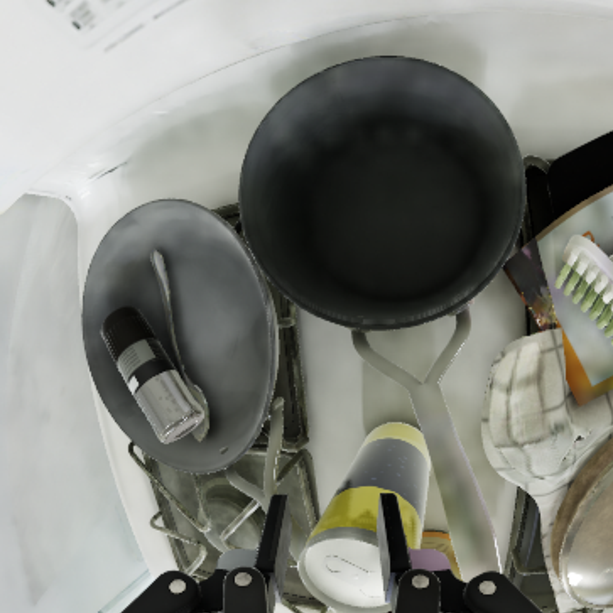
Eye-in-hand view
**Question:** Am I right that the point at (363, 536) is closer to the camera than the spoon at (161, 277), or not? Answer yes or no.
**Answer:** Yes

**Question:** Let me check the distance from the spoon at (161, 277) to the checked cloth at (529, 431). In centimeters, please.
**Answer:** 29.8cm

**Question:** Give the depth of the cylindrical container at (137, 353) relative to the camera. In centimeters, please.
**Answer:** 25.5cm

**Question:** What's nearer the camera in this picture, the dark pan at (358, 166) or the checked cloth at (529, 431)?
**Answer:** The checked cloth

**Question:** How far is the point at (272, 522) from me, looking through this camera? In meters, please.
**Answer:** 0.102m

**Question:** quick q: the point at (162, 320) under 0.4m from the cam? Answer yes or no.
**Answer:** Yes

